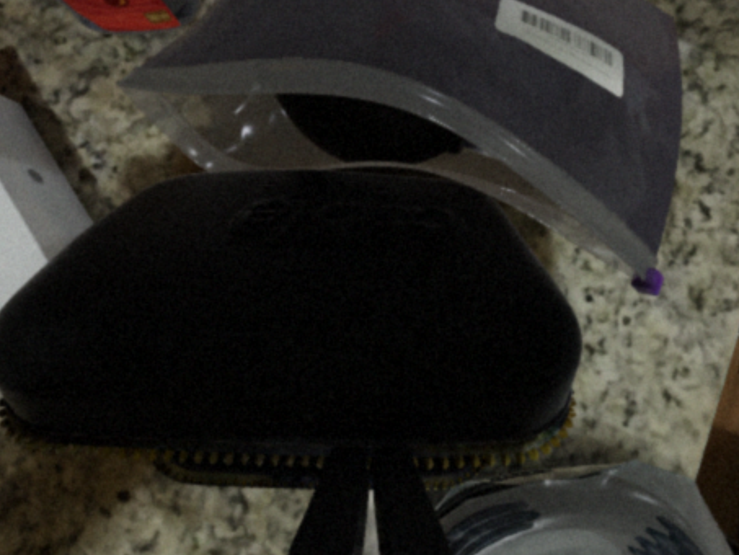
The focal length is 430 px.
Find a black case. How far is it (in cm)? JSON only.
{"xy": [320, 271], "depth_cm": 10.1}
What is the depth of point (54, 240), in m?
0.170
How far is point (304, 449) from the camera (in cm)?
9.0
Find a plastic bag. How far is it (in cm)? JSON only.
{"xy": [433, 22], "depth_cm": 12.7}
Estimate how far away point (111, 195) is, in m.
0.209
